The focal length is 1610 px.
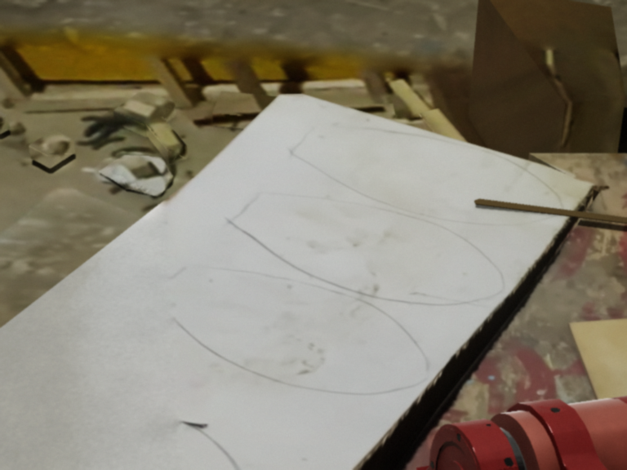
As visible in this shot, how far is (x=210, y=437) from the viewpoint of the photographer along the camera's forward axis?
1.194 meters

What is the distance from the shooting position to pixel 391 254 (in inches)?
54.99

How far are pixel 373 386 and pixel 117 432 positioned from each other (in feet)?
0.653

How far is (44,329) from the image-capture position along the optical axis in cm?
131.4

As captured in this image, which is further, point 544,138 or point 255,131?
point 544,138

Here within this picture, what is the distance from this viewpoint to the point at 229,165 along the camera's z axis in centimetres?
153.3

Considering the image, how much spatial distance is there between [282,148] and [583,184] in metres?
0.290

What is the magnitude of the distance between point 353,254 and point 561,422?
70.1 centimetres

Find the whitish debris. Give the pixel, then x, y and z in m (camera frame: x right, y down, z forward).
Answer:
[148,179], at (-0.226, -0.077, 2.219)

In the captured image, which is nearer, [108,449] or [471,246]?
[108,449]

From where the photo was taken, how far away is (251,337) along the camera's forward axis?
4.263 feet

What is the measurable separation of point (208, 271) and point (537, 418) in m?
0.699

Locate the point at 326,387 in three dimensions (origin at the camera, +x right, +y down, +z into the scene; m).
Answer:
(0.010, 0.118, 1.242)

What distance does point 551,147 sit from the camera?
2.081 m

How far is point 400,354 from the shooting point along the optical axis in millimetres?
1276

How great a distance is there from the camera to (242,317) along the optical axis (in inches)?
52.06

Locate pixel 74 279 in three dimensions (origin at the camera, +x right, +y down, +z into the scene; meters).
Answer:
(-0.204, 0.038, 1.375)

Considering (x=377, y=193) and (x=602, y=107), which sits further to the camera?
(x=602, y=107)
